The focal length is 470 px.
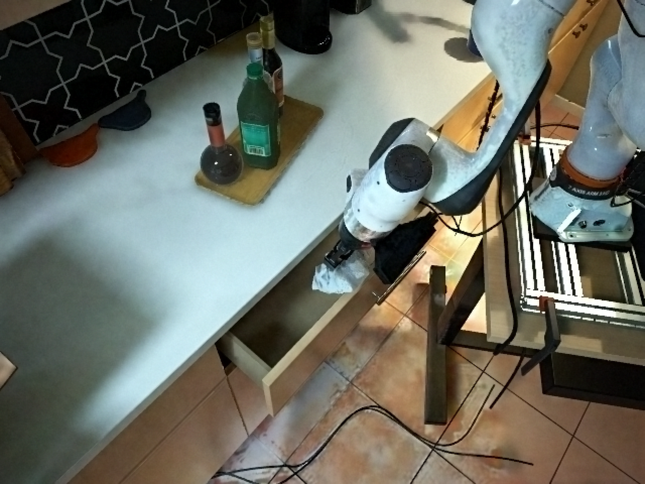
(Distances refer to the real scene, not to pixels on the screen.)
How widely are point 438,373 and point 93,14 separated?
1.465 metres

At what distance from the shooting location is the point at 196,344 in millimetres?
831

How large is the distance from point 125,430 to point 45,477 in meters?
0.137

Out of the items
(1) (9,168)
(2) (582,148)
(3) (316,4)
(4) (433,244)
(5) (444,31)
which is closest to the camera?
(2) (582,148)

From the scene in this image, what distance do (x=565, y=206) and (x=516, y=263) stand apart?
0.167 metres

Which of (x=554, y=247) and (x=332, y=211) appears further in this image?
(x=554, y=247)

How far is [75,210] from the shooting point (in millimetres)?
987

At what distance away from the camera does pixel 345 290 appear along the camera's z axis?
90.5cm

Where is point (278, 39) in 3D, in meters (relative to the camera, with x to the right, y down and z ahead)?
(-0.125, -0.577, 1.352)

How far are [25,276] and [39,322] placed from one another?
0.355 feet

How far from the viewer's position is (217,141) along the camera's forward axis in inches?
37.23

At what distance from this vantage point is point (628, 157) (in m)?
0.906

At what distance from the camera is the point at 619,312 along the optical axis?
3.229 ft

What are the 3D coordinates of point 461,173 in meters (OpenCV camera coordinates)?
(0.206, -0.101, 0.704)

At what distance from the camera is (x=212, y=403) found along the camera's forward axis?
3.578ft

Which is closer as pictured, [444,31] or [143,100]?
[143,100]

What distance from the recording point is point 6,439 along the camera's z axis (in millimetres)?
731

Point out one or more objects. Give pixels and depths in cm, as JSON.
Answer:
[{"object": "round dark bottle", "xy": [220, 153], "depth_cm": 97.3}, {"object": "green bottle", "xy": [255, 122], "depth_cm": 95.2}]
